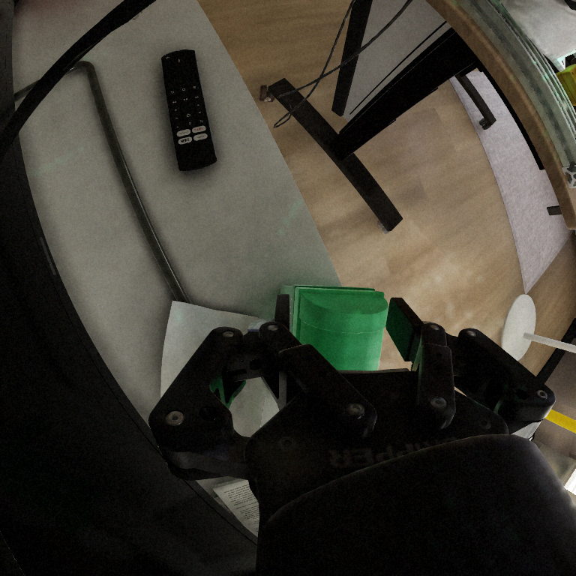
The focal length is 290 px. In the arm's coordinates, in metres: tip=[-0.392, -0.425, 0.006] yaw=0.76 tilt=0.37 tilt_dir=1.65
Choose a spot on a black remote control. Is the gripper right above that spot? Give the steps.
Black remote control: at (184, 64)
Going straight down, the gripper lands at: (312, 296)
Error right in the image: about -0.124 m
Error up in the image: about 0.242 m
Image right, in the arm's axes = (cos(yaw), sin(yaw)) = (cos(0.76), sin(0.76)) = (0.725, 0.689)
Image up, in the arm's axes = (-sin(yaw), cos(yaw)) = (-0.689, 0.725)
Move = error right * image right + error up * image up = -0.124 * (0.725, 0.689) + 0.242 * (-0.689, 0.725) = (-0.257, 0.090) m
Target = tip + move = (-0.392, -0.425) + (-0.257, 0.090) = (-0.649, -0.335) m
Length of the move = sqrt((-0.257)^2 + 0.090^2) = 0.272 m
Lined up (within 0.02 m)? 0.272 >= 0.02, so no
